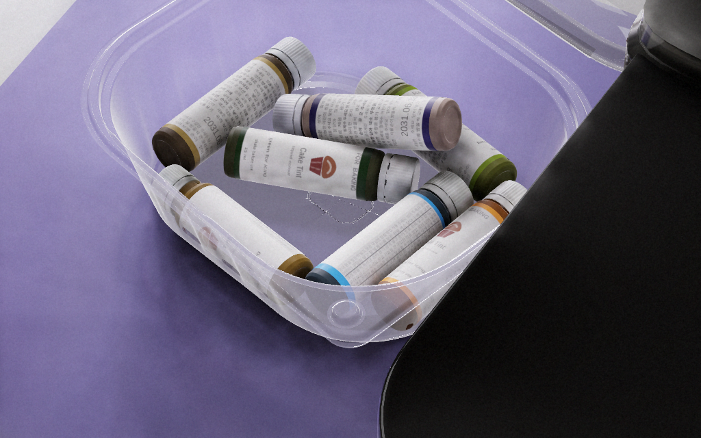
> How far is the white bottle at 253,88 from where the picture was taken (m)? Leave out the unit.
1.135
> Along the viewing direction, how far away is the spot at 465,432 (m)? Leave out the unit.
0.683
> What's the camera's distance to the spot at 483,226 (m)? Leave out the unit.
1.082
> How far off is the spot at 497,151 from the white bottle at 253,88 (m)? Leave out the unit.
0.107
> Quick one: depth of the spot at 53,257 (m)? Leave out the unit.
1.107
